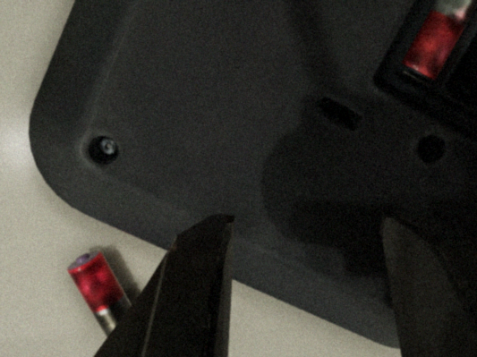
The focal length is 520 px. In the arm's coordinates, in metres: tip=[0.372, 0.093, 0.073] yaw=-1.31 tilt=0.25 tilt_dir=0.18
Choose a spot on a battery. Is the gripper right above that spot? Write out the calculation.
Battery: pixel (93, 267)
Spot straight below the gripper: (304, 192)
Error right in the image ≈ -0.056 m
Error up in the image ≈ -0.025 m
Image right, in the arm's axes = (cos(yaw), sin(yaw)) = (cos(-1.31), sin(-1.31)) = (0.258, -0.966)
Image up, in the arm's axes = (-sin(yaw), cos(yaw)) = (0.966, 0.258)
Move = error right × image right + error up × image up = -0.056 × (0.258, -0.966) + (-0.025) × (0.966, 0.258) = (-0.039, 0.048) m
Goal = tip + move = (0.372, 0.093) + (-0.039, 0.048) = (0.333, 0.141) m
Length of the move = √((-0.039)² + 0.048²) = 0.062 m
Lined up (within 0.02 m)? 0.062 ≥ 0.02, so no
